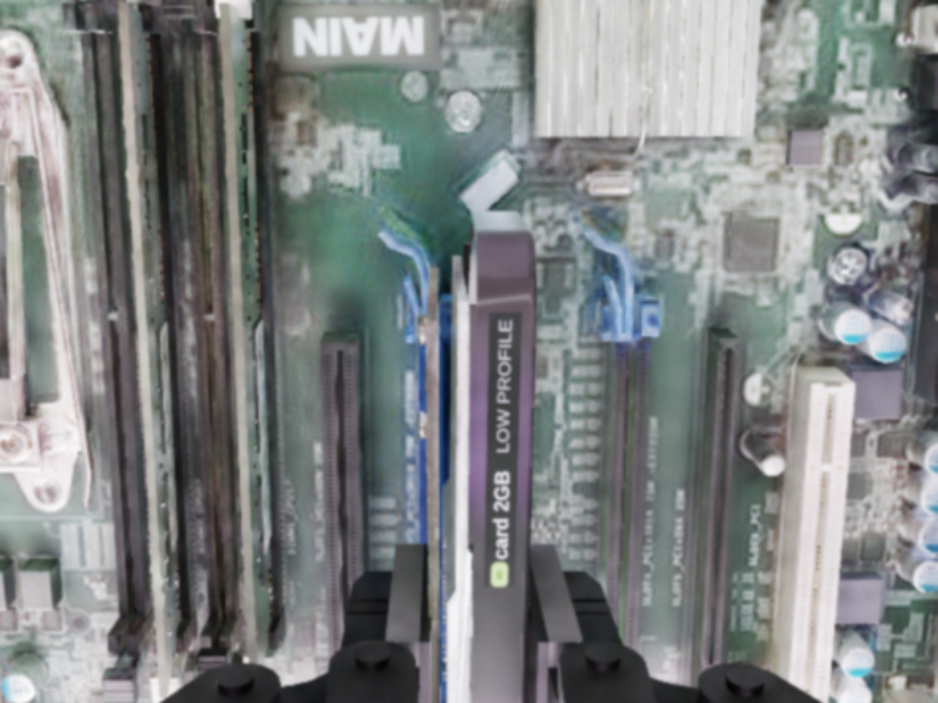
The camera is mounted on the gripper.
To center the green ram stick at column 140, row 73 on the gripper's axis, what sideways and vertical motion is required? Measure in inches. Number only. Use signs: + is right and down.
[-2.5, -3.6]

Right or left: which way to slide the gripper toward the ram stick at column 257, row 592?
left

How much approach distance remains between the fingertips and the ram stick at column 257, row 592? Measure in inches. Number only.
1.1

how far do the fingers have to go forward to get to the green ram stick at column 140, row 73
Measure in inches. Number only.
1.5

